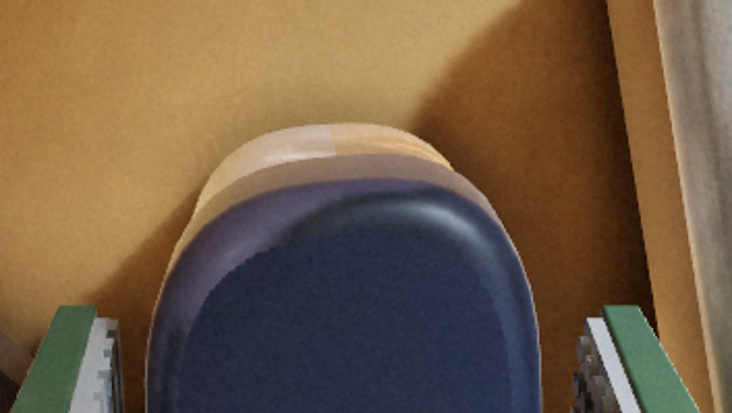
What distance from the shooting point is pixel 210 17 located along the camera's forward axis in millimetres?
181

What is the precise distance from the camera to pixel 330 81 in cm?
18.4

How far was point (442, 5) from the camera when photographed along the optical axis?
7.19 inches

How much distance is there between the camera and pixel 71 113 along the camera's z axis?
18.4 centimetres

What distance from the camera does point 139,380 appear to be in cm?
19.3

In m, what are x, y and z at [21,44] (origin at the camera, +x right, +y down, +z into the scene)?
(-0.049, -0.023, 0.181)

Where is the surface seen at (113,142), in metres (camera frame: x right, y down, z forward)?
(-0.037, -0.009, 0.185)

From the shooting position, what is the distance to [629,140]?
0.604 feet

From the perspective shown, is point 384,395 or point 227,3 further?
point 227,3

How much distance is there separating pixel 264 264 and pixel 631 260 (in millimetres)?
73

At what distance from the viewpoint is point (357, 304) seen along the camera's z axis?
140 mm

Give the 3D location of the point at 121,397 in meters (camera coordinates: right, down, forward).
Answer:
(-0.030, 0.024, 0.160)

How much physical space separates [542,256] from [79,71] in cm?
7.2

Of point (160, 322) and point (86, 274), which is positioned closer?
point (160, 322)

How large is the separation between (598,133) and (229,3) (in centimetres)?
5.6

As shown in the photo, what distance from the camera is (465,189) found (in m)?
0.146

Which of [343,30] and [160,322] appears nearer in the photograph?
[160,322]

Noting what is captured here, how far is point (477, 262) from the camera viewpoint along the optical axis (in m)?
0.140

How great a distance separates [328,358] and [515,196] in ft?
0.188

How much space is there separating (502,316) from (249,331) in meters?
0.027
